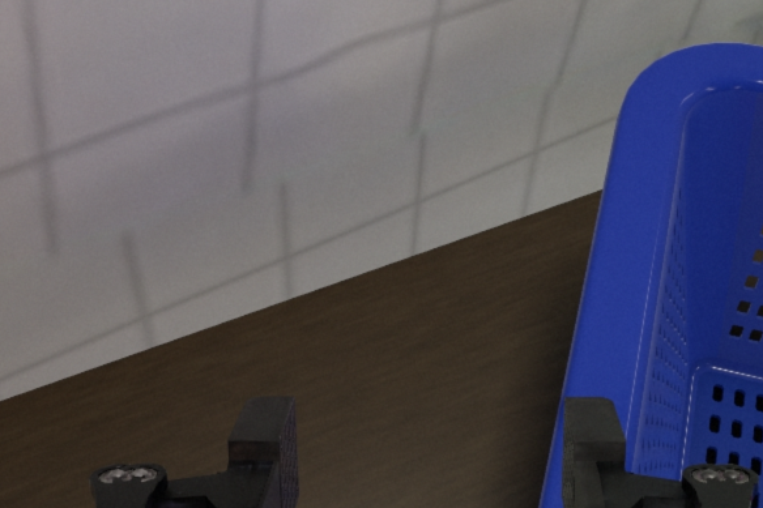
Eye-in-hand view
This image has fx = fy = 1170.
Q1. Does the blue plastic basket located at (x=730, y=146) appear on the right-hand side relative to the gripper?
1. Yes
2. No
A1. 1

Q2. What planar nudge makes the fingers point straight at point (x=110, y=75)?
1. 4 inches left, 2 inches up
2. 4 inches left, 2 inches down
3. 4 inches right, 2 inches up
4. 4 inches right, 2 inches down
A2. 1

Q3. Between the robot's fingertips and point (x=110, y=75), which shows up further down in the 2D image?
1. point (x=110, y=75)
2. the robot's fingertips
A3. 2

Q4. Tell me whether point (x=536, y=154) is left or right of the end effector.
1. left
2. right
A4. 2

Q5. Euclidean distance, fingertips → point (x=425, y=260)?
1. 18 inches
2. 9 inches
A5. 2

